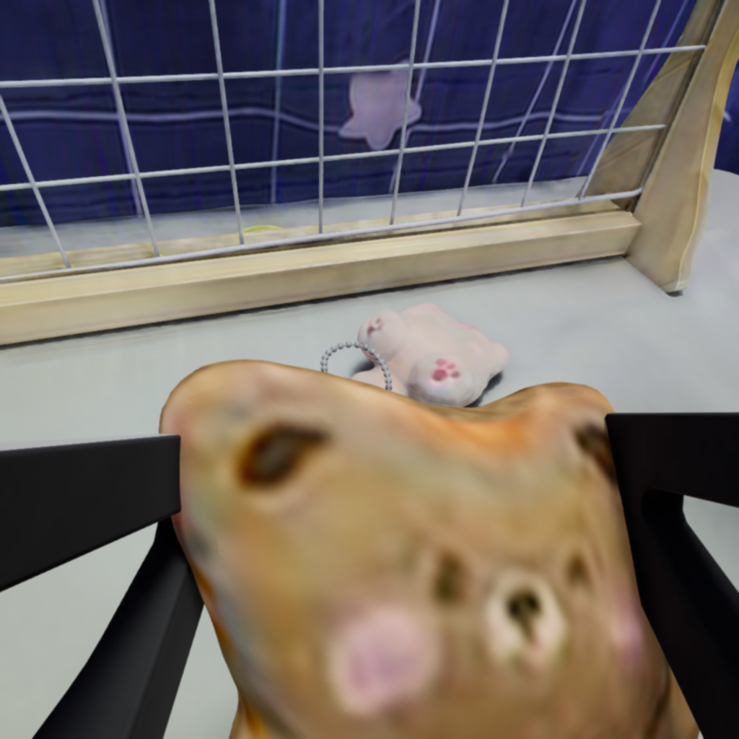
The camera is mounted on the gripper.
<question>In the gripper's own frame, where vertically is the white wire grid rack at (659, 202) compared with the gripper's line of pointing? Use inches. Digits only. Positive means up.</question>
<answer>1.6</answer>
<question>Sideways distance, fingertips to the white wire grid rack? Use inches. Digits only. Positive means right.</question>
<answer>8.0</answer>
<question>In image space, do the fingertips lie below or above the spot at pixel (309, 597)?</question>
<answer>above</answer>
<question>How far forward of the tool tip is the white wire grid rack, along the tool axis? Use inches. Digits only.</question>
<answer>13.1</answer>
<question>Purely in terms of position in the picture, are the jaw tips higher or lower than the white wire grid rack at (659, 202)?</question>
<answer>lower</answer>
